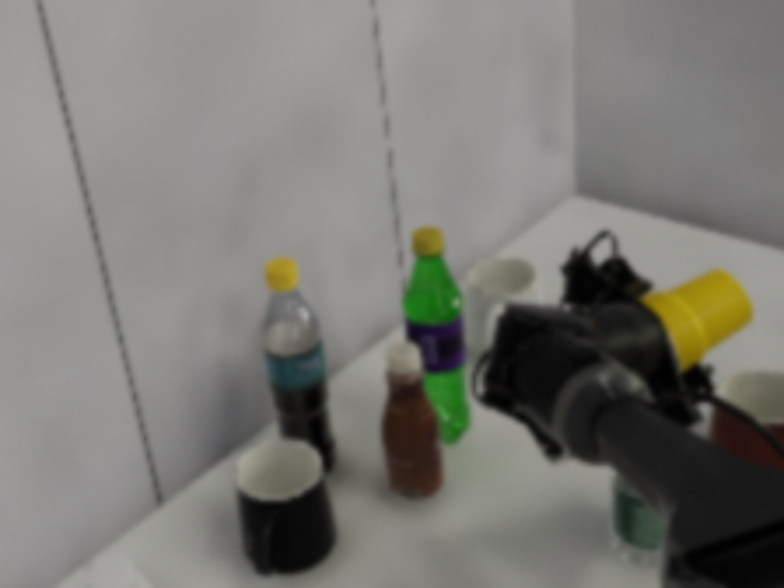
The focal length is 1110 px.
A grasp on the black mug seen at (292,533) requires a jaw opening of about 8.6 cm.
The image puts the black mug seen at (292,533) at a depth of 100.4 cm.
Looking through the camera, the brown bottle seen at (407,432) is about 105.1 cm away.
